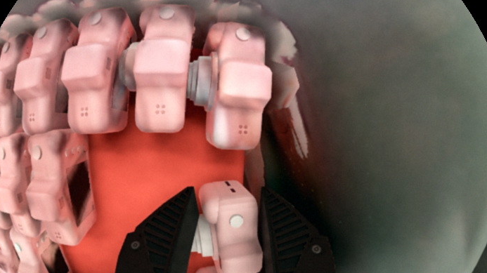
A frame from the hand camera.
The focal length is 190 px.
Give me the side offset to the point at column 126, row 1, measured from the fingertips.
[1] 6.3 cm right
[2] 6.3 cm left
[2] 6.3 cm left
Tell me the gap between the fingertips and the point at column 298, row 161.
[1] 9.3 cm
[2] 28.1 cm
[3] 16.1 cm
[4] 5.3 cm
[4] 5.3 cm
Determine the displacement, expressed in the gripper frame, that brings the fingertips to the point at column 261, row 16.
[1] 2.1 cm left; 11.6 cm down; 3.3 cm forward
[2] 2.1 cm right; 11.6 cm up; 3.3 cm forward
[3] 2.1 cm left; 11.6 cm up; 3.3 cm forward
[4] 2.1 cm right; 11.6 cm down; 3.3 cm forward
[2] 2.1 cm right; 11.6 cm up; 3.3 cm forward
How far in front of the tool tip does the point at column 126, row 1 sit along the approach axis, ignoring sideways offset?
[1] 2.1 cm
[2] 1.0 cm
[1] 2.1 cm
Looking through the wrist camera, do I go up or down to face the point at column 126, row 1 head-on?
[1] down
[2] up
[2] up
